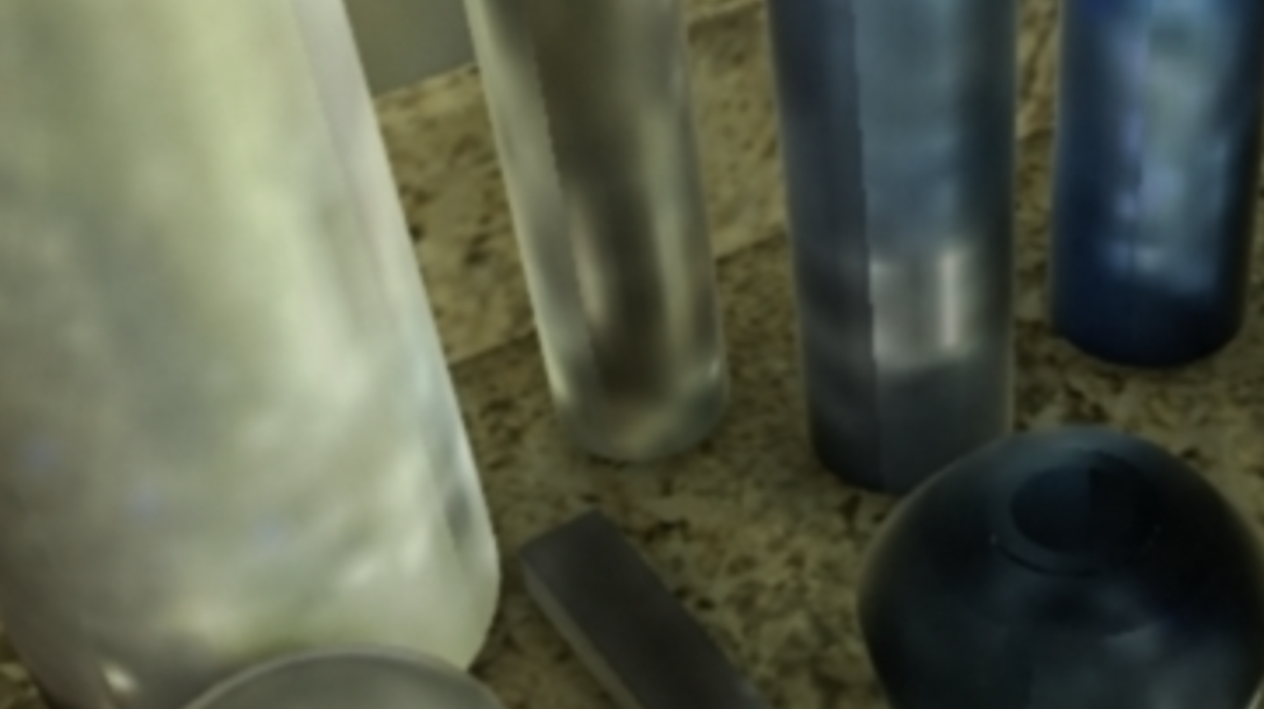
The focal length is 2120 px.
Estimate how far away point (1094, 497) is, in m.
0.62
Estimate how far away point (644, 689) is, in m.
0.61
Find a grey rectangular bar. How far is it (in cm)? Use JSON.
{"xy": [682, 693], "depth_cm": 61.2}
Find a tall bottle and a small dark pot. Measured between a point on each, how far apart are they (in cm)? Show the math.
Tall bottle: pixel (539, 29), depth ≈ 58.5 cm
Small dark pot: pixel (1160, 609), depth ≈ 57.2 cm
Gap in the image plane ≈ 23.3 cm
Depth gap = 58.5 − 57.2 = 1.3 cm
Total distance = √(gap in the image plane² + depth gap²) = √(23.3² + 1.3²) = 23.3 cm
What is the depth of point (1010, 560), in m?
0.58
